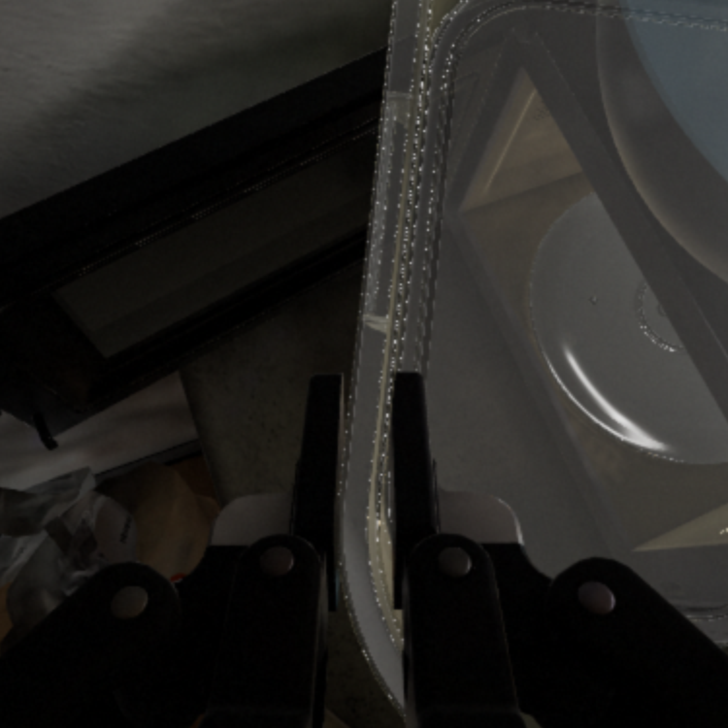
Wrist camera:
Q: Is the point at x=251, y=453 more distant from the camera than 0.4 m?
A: Yes.
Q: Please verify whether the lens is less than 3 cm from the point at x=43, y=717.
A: No.
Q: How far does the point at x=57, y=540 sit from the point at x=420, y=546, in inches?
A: 43.0 in.
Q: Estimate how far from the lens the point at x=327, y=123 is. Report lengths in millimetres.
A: 384 mm.
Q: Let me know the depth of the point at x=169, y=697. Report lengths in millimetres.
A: 96 mm.
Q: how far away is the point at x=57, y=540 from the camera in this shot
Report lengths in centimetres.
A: 106.1 cm.
